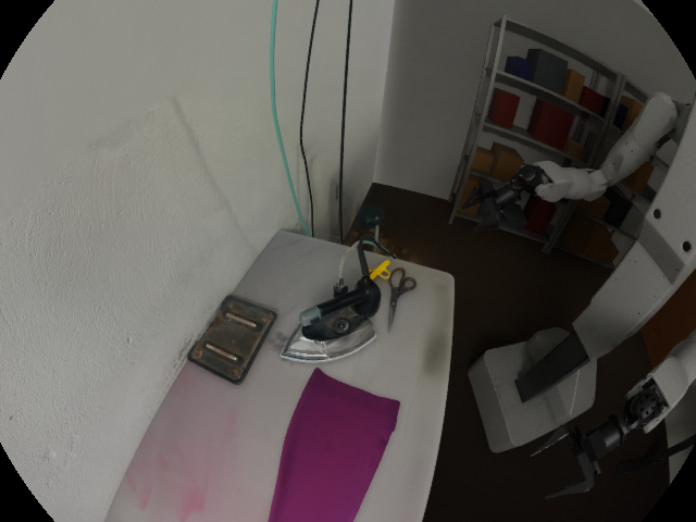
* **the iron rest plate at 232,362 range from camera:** 54.8 centimeters
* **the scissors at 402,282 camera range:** 75.8 centimeters
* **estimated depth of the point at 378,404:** 51.3 centimeters
